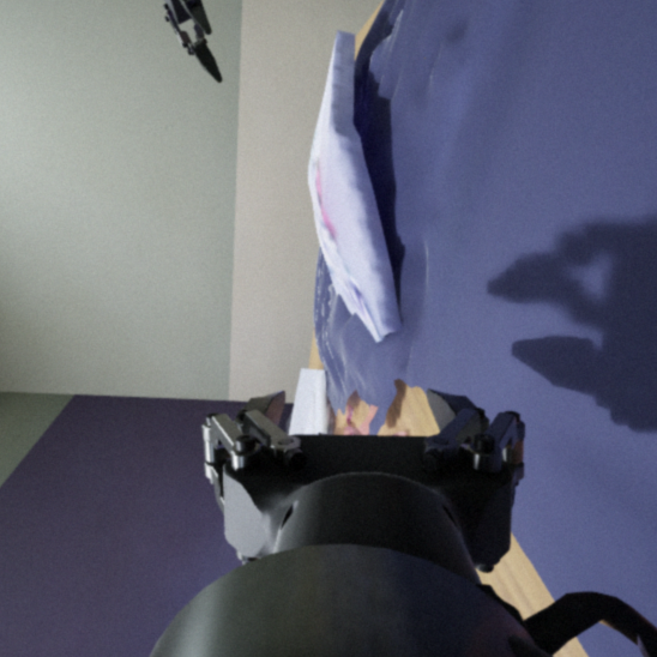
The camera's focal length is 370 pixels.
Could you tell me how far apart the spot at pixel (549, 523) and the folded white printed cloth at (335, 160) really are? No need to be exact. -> About 35 cm.
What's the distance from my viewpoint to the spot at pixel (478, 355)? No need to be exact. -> About 28 cm.
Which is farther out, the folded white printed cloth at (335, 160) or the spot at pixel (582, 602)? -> The folded white printed cloth at (335, 160).
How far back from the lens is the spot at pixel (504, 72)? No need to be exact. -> About 26 cm.
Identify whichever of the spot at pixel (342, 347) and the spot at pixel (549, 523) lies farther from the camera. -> The spot at pixel (342, 347).
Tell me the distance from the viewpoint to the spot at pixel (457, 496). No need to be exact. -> About 11 cm.
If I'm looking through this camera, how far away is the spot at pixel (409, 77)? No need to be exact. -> About 35 cm.
